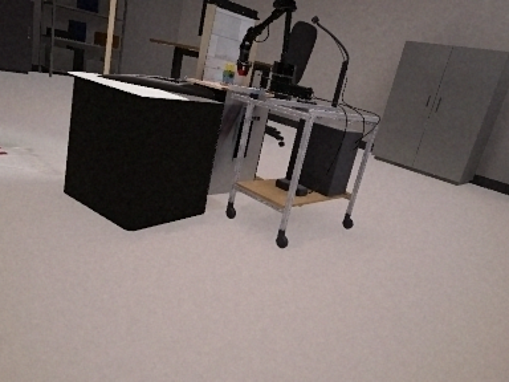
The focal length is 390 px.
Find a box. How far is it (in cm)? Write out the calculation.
Pixel: (169, 163)
Endpoints: (67, 144), (211, 169)
Size in the image = sqrt((211 - 67)^2 + (169 - 144)^2) = 146 px
Physical size: about 58.3 cm
Distance = focal length * physical size / size in the image = 390 * 58.3 / 146 = 155.7 cm
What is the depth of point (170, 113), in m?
1.385
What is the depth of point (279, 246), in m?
1.552
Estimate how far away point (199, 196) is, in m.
1.672
